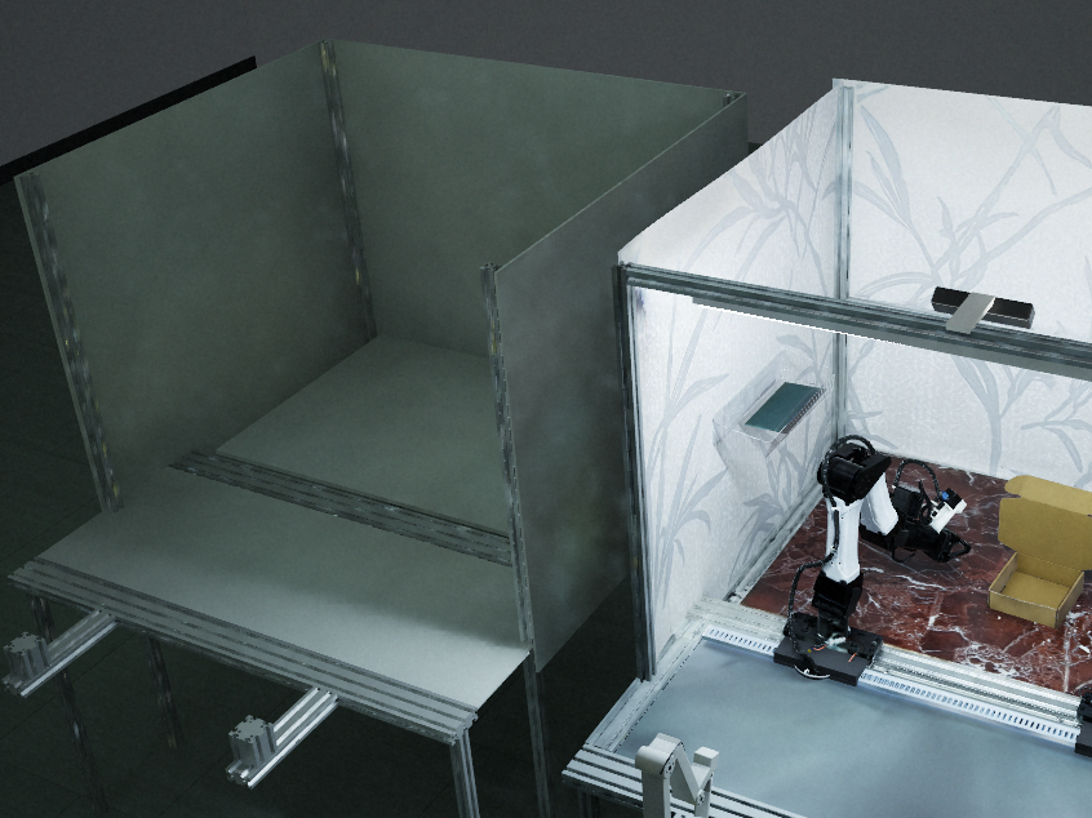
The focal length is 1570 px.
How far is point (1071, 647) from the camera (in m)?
3.202
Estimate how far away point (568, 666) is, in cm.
440.2
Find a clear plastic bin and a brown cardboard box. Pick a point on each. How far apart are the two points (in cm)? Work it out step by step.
Clear plastic bin: pixel (788, 361), depth ~ 353.7 cm
Brown cardboard box: pixel (1057, 510), depth ~ 328.7 cm
Gap across the image ~ 63.1 cm
Depth gap = 353.7 - 328.7 = 25.0 cm
Distance = sqrt(gap across the image**2 + depth gap**2) = sqrt(63.1**2 + 25.0**2) = 67.9 cm
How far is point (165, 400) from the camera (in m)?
3.916
